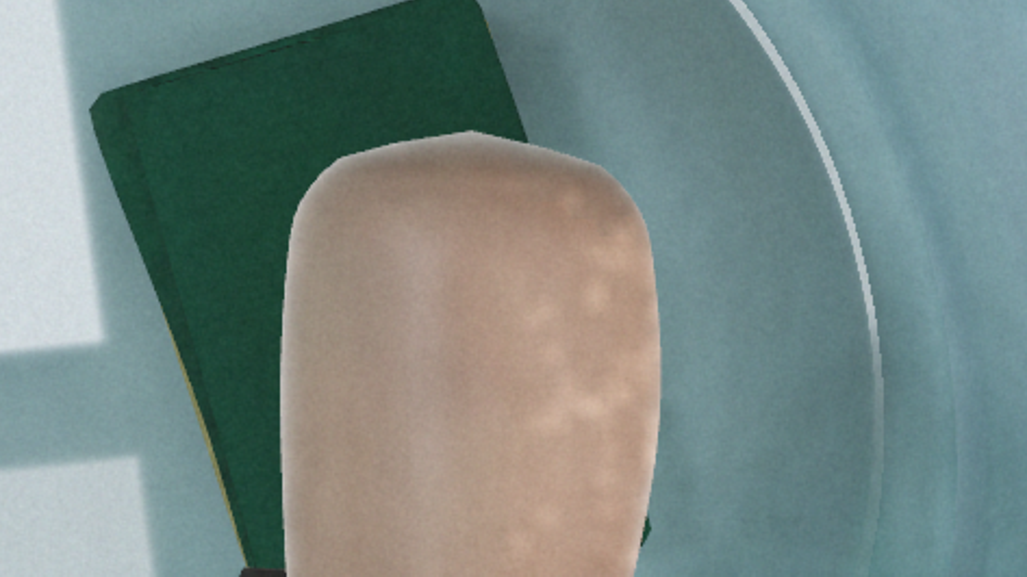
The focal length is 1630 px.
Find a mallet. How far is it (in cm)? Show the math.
Pixel: (396, 335)
Edge pixels: (282, 353), (659, 353)
Span in pixels = 659 − 282 = 377 px
True span ≈ 3.0 cm
Depth = focal length × true span ÷ span in pixels = 1630 × 3.0 ÷ 377 = 13.0 cm
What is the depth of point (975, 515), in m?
0.214
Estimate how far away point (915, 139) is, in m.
0.208
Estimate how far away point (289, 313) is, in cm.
13.0
